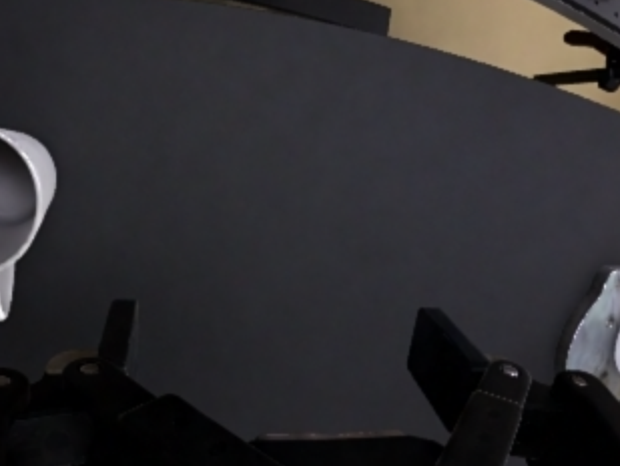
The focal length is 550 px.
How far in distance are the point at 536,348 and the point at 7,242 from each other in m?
0.53

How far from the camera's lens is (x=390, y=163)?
1.526 feet

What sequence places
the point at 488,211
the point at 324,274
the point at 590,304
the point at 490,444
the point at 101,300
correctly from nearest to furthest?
1. the point at 490,444
2. the point at 101,300
3. the point at 324,274
4. the point at 488,211
5. the point at 590,304

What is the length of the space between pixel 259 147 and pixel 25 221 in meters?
0.19

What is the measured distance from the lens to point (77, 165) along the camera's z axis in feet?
1.25

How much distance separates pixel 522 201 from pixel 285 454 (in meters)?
0.48

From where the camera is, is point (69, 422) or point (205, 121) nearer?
point (69, 422)

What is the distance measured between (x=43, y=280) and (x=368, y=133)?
11.27 inches

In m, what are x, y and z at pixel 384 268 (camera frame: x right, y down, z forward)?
(0.065, 0.030, 0.483)

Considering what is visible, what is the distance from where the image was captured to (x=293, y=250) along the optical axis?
45.1cm

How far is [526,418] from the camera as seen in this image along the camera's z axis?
0.12m

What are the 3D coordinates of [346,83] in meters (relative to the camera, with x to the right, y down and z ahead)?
(0.032, -0.120, 0.439)

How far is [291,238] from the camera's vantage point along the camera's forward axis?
17.67 inches

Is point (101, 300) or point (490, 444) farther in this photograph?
point (101, 300)

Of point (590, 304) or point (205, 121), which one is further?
point (590, 304)

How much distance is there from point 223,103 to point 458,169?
0.22 m

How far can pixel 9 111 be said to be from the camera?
35.6cm

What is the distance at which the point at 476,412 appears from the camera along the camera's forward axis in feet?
0.34

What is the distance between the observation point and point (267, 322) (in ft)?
1.50

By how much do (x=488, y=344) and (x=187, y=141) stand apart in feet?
1.17

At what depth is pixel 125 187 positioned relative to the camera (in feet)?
1.30

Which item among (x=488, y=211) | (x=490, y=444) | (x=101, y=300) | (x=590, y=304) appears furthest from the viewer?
(x=590, y=304)

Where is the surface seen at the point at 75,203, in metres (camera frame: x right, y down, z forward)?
(-0.174, -0.023, 0.386)
